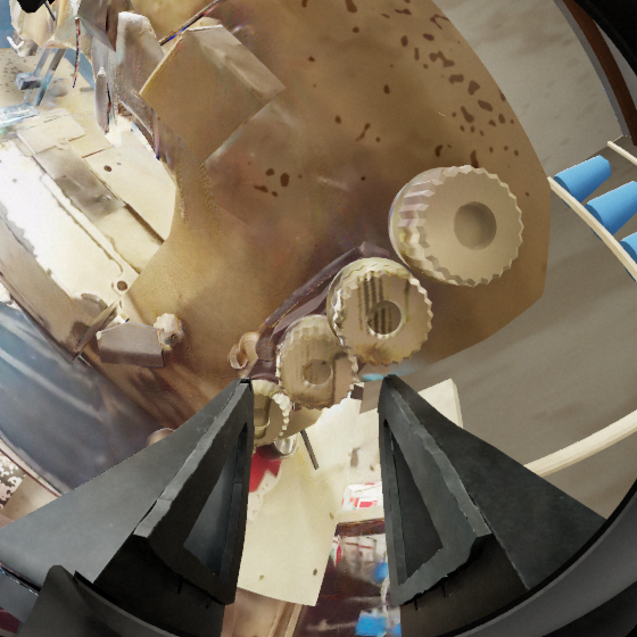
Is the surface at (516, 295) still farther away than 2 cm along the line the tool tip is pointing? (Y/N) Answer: Y
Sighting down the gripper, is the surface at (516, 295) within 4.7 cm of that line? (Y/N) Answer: N
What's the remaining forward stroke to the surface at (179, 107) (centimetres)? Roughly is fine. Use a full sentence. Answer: The along-axis distance from the fingertips to the surface at (179, 107) works out to 2 cm.
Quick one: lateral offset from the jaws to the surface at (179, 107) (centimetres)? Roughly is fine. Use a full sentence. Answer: For the fingers to line up with the surface at (179, 107), the hand should shift 4 cm left.
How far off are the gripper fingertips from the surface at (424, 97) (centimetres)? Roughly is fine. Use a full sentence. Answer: Measured from the fingertips, the surface at (424, 97) is 11 cm away.
